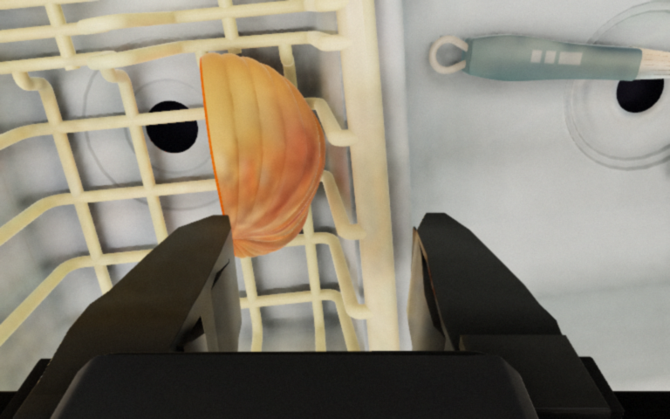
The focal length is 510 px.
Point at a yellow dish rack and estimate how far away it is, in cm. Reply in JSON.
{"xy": [365, 160], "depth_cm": 12.5}
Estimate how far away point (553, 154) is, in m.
0.200
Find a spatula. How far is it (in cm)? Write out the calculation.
Location: (527, 58)
Edges: (549, 40), (549, 79)
Span in the image = 79 - 40 = 39 px
Real span ~ 1.3 cm
Depth = focal length * real span / span in the image = 510 * 1.3 / 39 = 17.0 cm
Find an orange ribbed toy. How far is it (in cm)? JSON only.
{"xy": [269, 134], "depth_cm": 12.6}
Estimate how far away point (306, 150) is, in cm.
13.2
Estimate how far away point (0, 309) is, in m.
0.172
